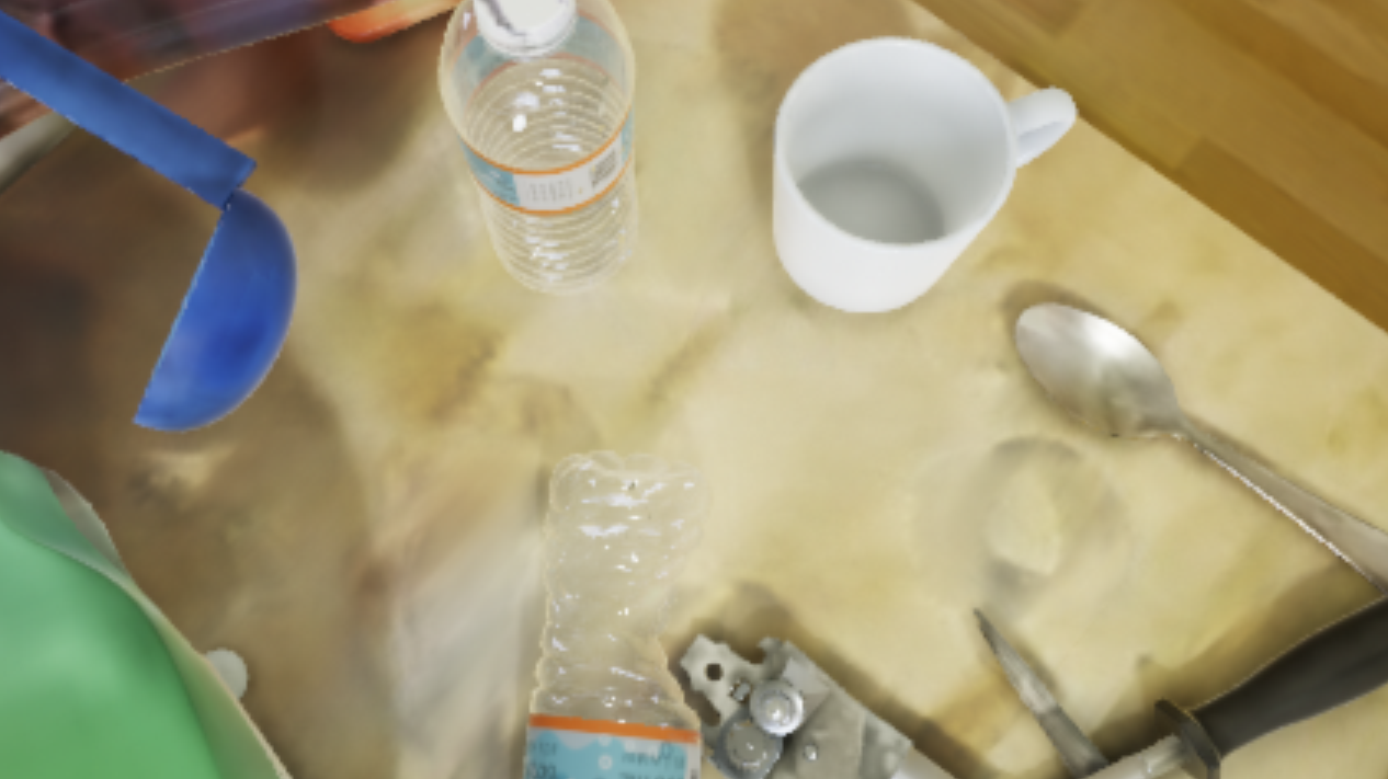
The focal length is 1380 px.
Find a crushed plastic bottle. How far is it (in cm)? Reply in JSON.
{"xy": [603, 586], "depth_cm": 49.5}
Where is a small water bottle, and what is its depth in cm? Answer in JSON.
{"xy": [511, 123], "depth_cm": 41.8}
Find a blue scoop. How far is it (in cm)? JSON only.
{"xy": [231, 317], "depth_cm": 39.3}
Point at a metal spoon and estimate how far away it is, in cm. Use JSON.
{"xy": [1136, 396], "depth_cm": 53.6}
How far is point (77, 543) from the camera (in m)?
0.35
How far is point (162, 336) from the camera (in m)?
0.58
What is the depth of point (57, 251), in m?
0.60
